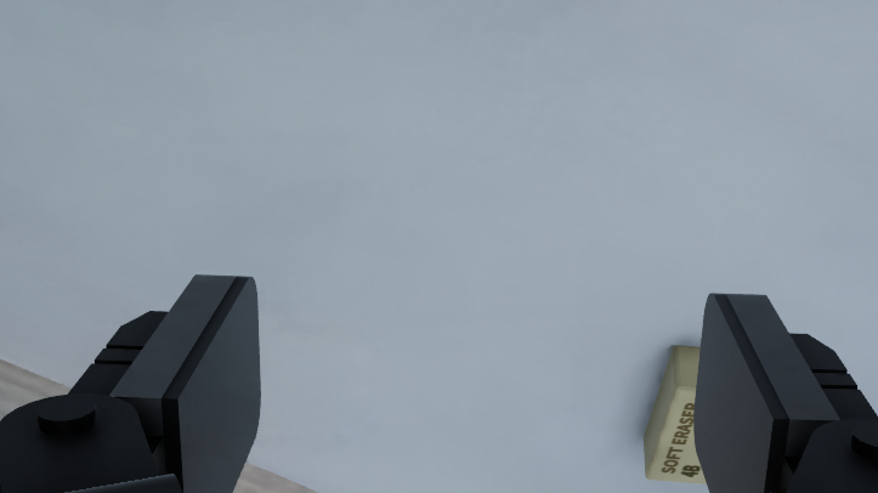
[request] whats the distance gripper tips -> point column 328, row 15
Use mm.
[reply] 103 millimeters from the fingertips.
[request] What's the approach distance from the fingertips to point column 566, row 417, in mm?
[reply] Roughly 154 millimeters ahead of the tips.
[request] How far do the fingertips need to slide left or right to match up with point column 566, row 417, in mm?
[reply] 20 millimeters to the right or so.
[request] Please tell me how far I should go up or down in the gripper's frame to center on point column 566, row 417. Use mm.
[reply] Move 87 millimeters down.
